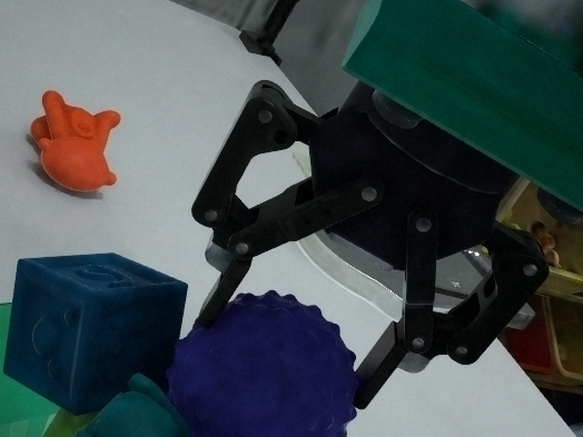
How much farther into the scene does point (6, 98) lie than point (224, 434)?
Just about 44.2 centimeters.

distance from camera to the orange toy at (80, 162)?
I'd say 73.8 centimeters.

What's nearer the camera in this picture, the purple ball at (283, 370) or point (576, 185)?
Point (576, 185) is nearer the lens.

